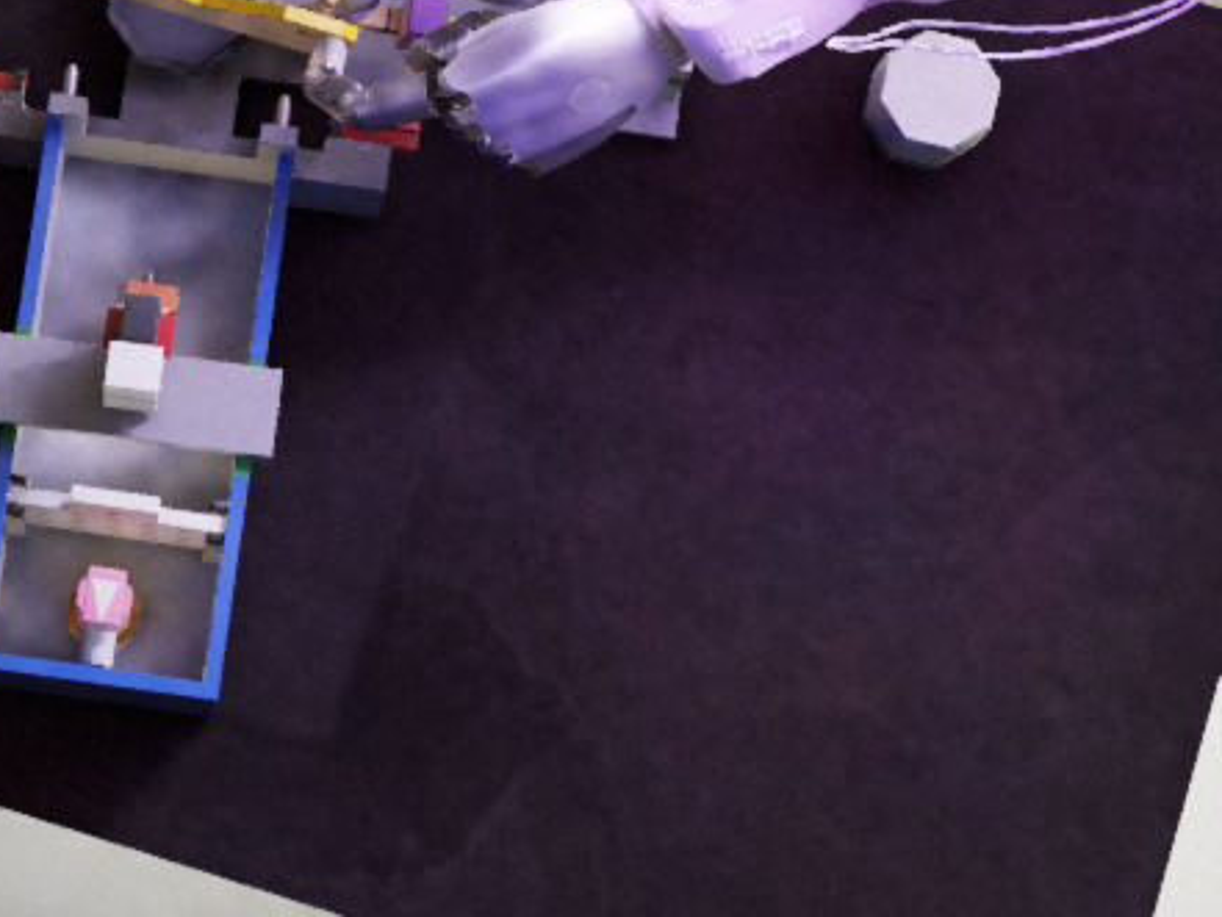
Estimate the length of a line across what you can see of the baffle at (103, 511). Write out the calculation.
Physical size ≈ 10.7 cm
Opposite edges: (8, 498), (221, 529)
Size in the image = √((221 − 8)² + (529 − 498)²) = 215 px
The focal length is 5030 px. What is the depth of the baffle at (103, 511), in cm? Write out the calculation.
Distance = focal length × physical size ÷ size in the image = 5030 × 10.7 ÷ 215 = 250.3 cm
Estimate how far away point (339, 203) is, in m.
2.625
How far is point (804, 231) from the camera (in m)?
2.664
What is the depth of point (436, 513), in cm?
263.1
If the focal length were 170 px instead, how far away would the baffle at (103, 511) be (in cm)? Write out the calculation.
Distance = focal length × physical size ÷ size in the image = 170 × 10.7 ÷ 215 = 8.5 cm
